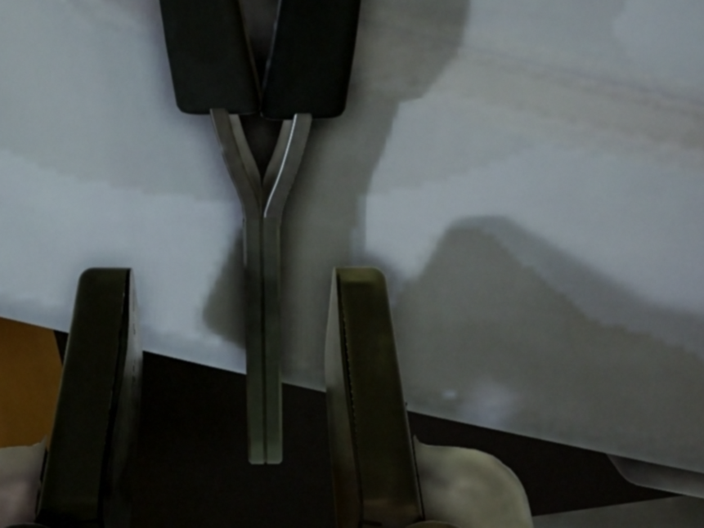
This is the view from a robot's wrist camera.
how far ahead of the gripper tips is the point at <600, 58> along its axis
(Unit: millimetres) Digits only.

38

How far does the arm still need to advance before the fingertips are even with the point at <102, 47> (millimetres)? Digits only.

35

The point at <274, 59> sideways from the fingers: how far (millimetres)?

right: 6

Forward gap along the gripper's axis between gripper tips and the point at <274, 59> (millimetres)? Digits only.

20

What's the left-right separation from the fingertips to the point at <600, 58> (millimetres)?

right: 58

Whether the point at <102, 47> is to the gripper's right. Yes or no?

no

